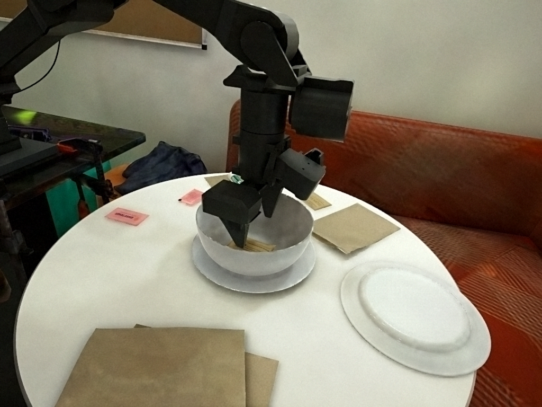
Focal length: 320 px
viewer distance to the pink rectangular packet at (192, 196) (mm)	617
est. distance the pink rectangular packet at (192, 196) to the brown paper at (339, 234) (mm)	288
farther from camera (the small tan sugar sachet at (317, 203) vs the white round plate at (416, 311))	small tan sugar sachet
camera range to the brown paper at (339, 234) (mm)	558
farther target (the spot at pixel (126, 225), the spot at pixel (394, 79))	spot at pixel (394, 79)
the small tan sugar sachet at (317, 203) distance from the spot at pixel (430, 124) (mm)	692
the spot at pixel (430, 124)/the spot at pixel (261, 144) farther from lens	spot at pixel (430, 124)
